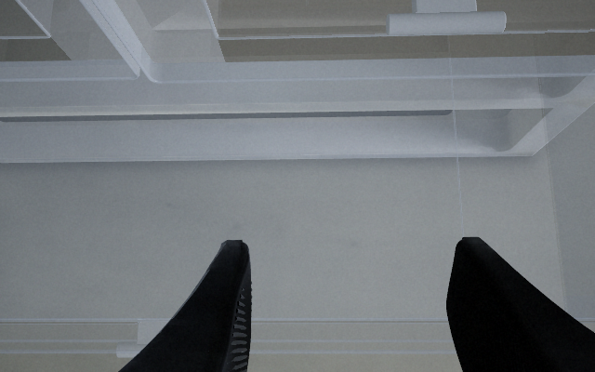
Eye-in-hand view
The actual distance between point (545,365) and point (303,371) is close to 225 mm.
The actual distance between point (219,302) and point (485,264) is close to 53 mm.
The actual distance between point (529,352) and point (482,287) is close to 22 mm.
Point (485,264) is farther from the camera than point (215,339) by 22 mm.
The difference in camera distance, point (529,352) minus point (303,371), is -206 mm.
